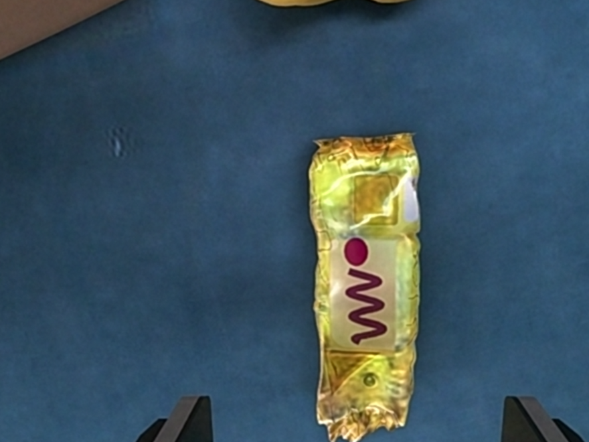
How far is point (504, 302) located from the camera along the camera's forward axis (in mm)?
220

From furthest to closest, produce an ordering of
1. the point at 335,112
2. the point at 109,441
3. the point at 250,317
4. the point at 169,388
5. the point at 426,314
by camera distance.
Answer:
the point at 109,441
the point at 169,388
the point at 250,317
the point at 426,314
the point at 335,112

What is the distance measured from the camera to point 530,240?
20.6 centimetres

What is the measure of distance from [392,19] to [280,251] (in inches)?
6.65

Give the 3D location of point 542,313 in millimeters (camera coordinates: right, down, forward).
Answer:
(175, 64, 218)

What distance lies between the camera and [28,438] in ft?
1.023

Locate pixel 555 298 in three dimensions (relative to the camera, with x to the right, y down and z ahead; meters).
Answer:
(0.182, 0.053, 0.213)

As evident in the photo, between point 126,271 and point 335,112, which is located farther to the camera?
point 126,271

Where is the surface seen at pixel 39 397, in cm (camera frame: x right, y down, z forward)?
(-18.9, 13.0, 30.0)

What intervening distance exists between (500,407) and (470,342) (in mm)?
57

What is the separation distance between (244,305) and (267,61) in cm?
16.9

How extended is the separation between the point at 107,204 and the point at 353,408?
0.686 feet

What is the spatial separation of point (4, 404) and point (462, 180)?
15.03 inches

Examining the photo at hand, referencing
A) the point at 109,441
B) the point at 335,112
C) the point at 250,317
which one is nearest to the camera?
the point at 335,112

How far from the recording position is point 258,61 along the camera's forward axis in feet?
0.681

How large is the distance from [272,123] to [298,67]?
0.131ft

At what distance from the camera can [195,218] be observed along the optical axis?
0.795 ft

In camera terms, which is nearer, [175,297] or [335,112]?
[335,112]

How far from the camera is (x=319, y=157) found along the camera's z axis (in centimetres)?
17.4

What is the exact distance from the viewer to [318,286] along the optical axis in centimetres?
19.1

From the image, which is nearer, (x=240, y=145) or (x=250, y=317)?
(x=240, y=145)

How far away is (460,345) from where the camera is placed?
0.233 metres

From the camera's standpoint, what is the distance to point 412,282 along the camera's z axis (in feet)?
0.580
